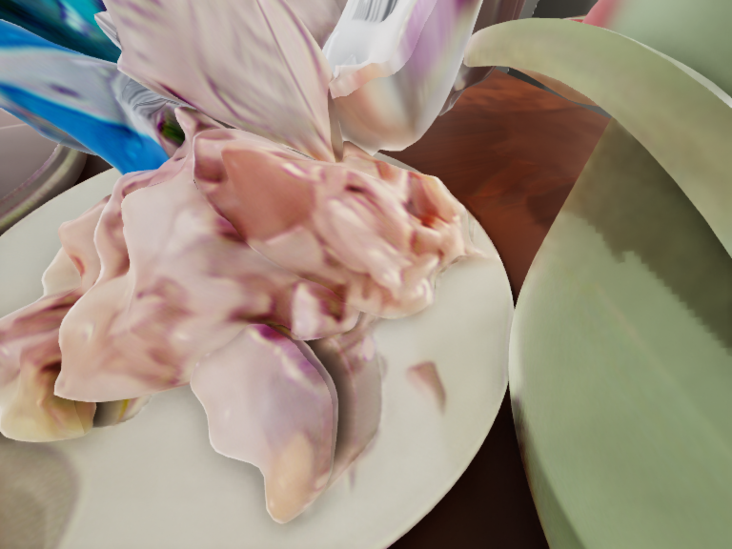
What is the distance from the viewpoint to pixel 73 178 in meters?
0.15

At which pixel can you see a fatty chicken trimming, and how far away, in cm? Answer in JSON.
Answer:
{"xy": [367, 255], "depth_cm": 9.5}

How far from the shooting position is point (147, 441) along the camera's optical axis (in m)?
0.08

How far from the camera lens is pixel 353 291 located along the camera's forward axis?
10.3 cm

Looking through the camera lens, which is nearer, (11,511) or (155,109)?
(11,511)

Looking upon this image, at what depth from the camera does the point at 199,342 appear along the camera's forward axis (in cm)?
7.4

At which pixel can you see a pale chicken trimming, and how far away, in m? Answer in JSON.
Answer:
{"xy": [257, 399], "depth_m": 0.072}

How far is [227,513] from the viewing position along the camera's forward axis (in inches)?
2.78

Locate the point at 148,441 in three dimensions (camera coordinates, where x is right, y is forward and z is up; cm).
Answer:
(-6.8, 8.0, -5.2)

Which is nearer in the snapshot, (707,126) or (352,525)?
(707,126)

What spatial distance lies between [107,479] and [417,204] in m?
0.15

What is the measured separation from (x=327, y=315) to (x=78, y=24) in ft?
0.54

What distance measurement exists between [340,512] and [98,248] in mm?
112

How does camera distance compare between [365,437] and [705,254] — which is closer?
[705,254]

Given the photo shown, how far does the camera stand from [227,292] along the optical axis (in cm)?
7.4

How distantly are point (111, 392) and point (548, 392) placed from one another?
0.368 feet

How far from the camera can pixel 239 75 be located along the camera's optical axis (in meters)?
0.08

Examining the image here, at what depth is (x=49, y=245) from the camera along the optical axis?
12.0 centimetres

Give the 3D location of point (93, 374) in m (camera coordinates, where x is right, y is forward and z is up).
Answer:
(-0.073, 0.068, -0.027)
